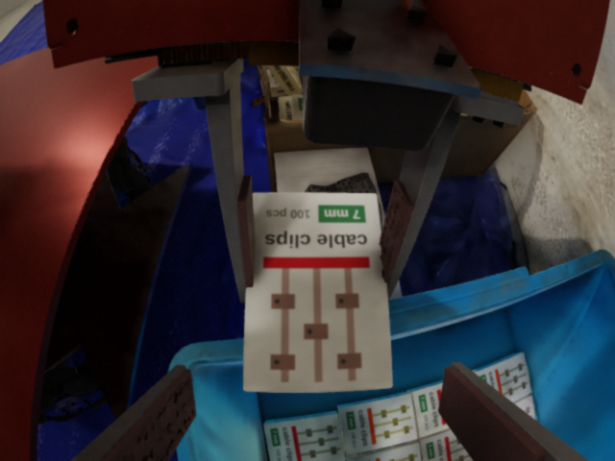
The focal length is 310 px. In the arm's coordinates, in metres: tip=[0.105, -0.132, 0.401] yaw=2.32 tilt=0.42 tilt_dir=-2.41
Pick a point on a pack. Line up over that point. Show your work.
Pack: pixel (383, 430)
Spot straight below the gripper: (309, 371)
Gap right in the picture ≈ 0.093 m
Gap up in the picture ≈ -0.084 m
Picture right, in the arm's axes = (cos(yaw), sin(yaw)) = (cos(2.32), sin(2.32)) = (-0.681, 0.732)
Picture up, in the arm's axes = (-sin(yaw), cos(yaw)) = (-0.732, -0.681)
Move = gap right × picture right + gap up × picture up = 0.093 × (-0.681, 0.732) + (-0.084) × (-0.732, -0.681) = (-0.002, 0.125) m
Goal = tip + move = (0.105, -0.132) + (-0.002, 0.125) = (0.103, -0.007) m
Length of the move = √((-0.002)² + 0.125²) = 0.125 m
Already lined up (within 0.02 m)? 0.125 ≥ 0.02, so no
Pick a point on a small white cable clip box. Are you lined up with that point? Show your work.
Small white cable clip box: pixel (329, 290)
Spot straight below the gripper: (309, 371)
Gap right in the picture ≈ 0.005 m
Gap up in the picture ≈ 0.043 m
Picture right, in the arm's axes = (cos(yaw), sin(yaw)) = (cos(2.32), sin(2.32)) = (-0.681, 0.732)
Picture up, in the arm's axes = (-sin(yaw), cos(yaw)) = (-0.732, -0.681)
Move = gap right × picture right + gap up × picture up = 0.005 × (-0.681, 0.732) + 0.043 × (-0.732, -0.681) = (-0.035, -0.026) m
Goal = tip + move = (0.105, -0.132) + (-0.035, -0.026) = (0.070, -0.158) m
Length of the move = √((-0.035)² + (-0.026)²) = 0.044 m
Lined up (within 0.02 m)? 0.044 ≥ 0.02, so no
